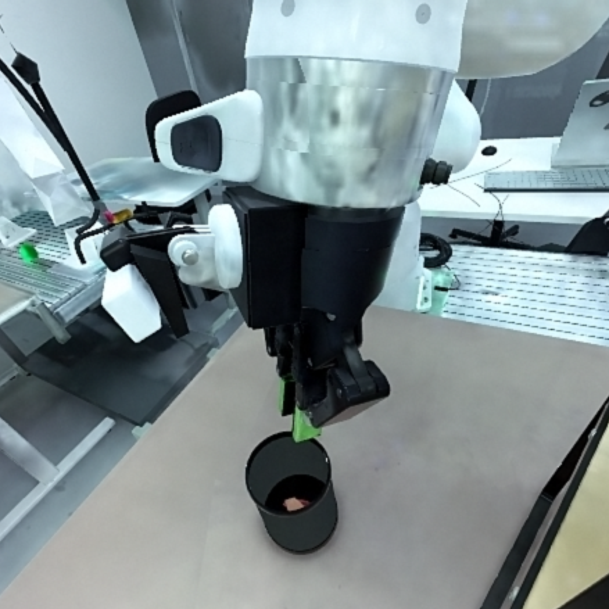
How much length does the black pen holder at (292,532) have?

121 mm

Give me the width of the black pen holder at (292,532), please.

69 mm

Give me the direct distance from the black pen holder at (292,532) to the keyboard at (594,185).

1163 mm

